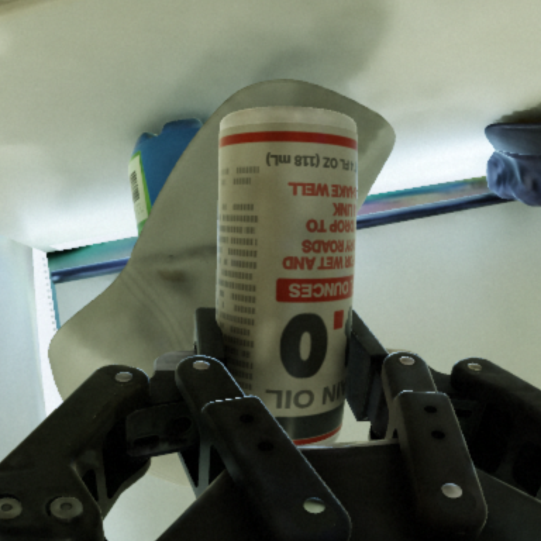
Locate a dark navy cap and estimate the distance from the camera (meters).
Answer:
[526,154], 0.467 meters

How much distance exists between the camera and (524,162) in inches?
18.95

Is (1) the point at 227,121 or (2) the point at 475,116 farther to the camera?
(2) the point at 475,116

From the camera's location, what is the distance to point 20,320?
0.501 meters

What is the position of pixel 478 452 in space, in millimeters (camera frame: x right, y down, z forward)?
(58, 50, 130)

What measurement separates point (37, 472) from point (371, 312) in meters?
0.547

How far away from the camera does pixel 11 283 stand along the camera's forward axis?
49.3 centimetres

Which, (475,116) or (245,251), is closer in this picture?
(245,251)

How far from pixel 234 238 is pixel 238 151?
0.024 m

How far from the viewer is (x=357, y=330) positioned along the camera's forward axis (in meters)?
0.155

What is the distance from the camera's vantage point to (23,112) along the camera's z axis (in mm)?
241

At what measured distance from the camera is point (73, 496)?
7.5cm

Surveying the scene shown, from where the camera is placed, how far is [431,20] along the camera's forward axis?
9.26 inches

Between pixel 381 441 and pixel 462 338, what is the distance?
55.0cm

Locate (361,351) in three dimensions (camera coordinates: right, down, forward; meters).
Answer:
(0.026, 0.023, 0.147)

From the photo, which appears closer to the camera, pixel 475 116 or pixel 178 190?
pixel 178 190

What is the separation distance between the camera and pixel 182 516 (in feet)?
0.260

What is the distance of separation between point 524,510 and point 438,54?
10.38 inches
